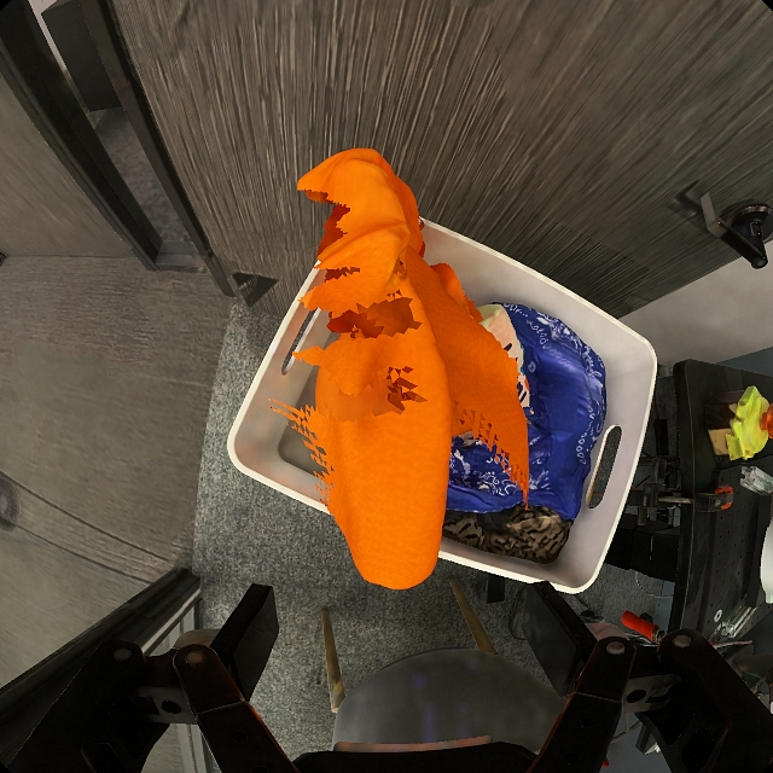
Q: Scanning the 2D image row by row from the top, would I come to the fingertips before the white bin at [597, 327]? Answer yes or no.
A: no
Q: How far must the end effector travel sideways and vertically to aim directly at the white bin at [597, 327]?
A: right 0.236m, then up 0.134m
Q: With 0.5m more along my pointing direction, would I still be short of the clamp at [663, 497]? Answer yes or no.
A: no
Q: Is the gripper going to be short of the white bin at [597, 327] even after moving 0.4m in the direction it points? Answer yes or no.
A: no
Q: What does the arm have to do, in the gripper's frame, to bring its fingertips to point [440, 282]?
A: right 0.041m, then up 0.158m, then forward 0.192m
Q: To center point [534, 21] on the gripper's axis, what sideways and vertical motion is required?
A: right 0.130m, then up 0.407m
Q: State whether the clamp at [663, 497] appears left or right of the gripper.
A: right
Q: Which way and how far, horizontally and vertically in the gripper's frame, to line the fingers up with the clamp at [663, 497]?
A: right 0.352m, then down 0.075m
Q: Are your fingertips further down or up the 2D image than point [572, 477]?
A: down
